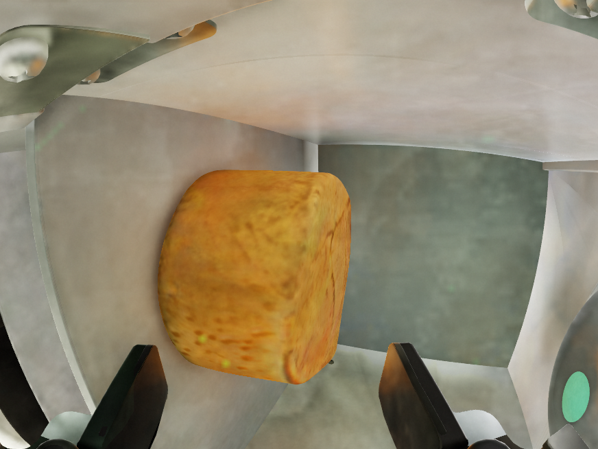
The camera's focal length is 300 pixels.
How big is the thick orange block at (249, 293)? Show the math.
Physical span ~ 8.8 cm
Endpoints: (237, 374), (268, 170)
Span in pixels = sqrt((268 - 237)**2 + (374 - 170)**2) = 206 px
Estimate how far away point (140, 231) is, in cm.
10.5
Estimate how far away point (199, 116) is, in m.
0.126
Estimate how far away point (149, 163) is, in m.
0.104
